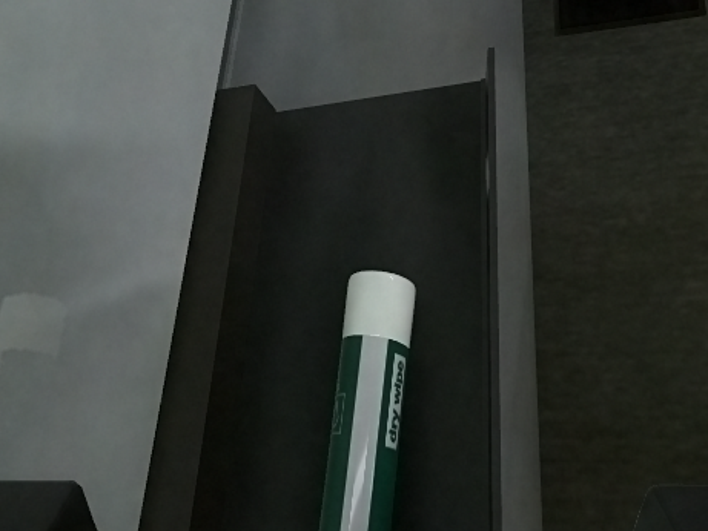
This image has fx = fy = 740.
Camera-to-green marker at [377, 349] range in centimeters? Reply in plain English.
About 16.9 cm.
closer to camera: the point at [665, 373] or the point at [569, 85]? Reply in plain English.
I'd say the point at [665, 373].
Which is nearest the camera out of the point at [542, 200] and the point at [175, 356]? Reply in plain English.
Looks like the point at [175, 356].
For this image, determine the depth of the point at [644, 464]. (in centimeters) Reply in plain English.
Depth: 97.3 cm.
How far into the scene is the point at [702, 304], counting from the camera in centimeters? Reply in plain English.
Depth: 102.7 cm.
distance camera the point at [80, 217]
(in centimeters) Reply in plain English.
The camera is 15.9 cm from the point at [80, 217].
